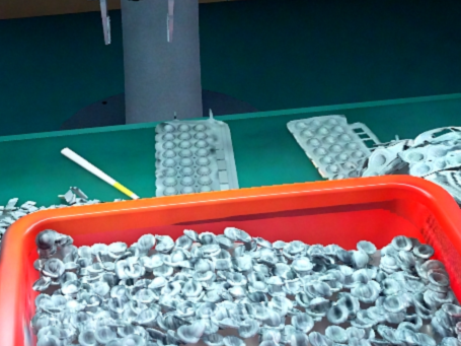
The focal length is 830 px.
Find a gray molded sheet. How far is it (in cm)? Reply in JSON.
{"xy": [174, 157], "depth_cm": 117.3}
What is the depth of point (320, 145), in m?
1.18
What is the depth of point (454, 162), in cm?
94.6
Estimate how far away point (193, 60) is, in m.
1.77
